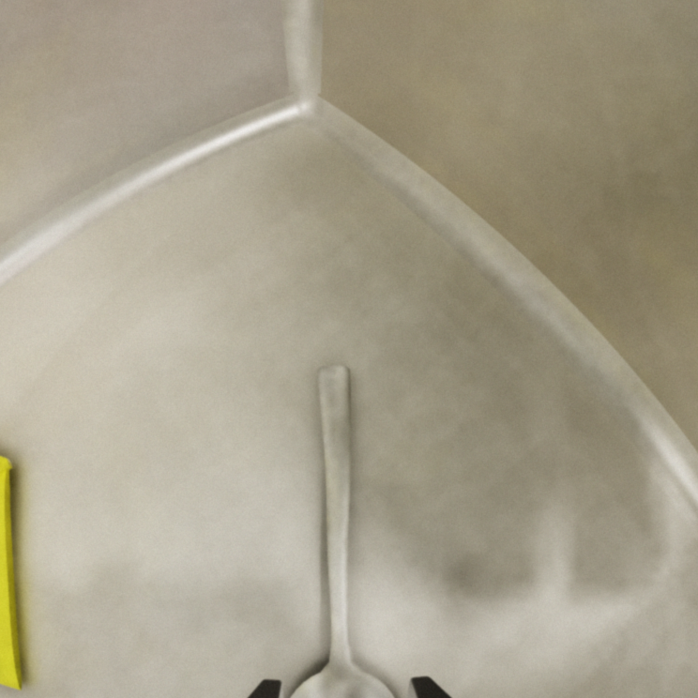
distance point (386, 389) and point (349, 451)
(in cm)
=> 2.6 cm.
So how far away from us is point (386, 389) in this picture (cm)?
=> 16.0 cm.
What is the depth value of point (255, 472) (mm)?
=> 146 mm.
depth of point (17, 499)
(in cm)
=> 13.7 cm.
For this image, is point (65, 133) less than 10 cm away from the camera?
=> No.
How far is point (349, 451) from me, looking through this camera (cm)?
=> 14.7 cm.
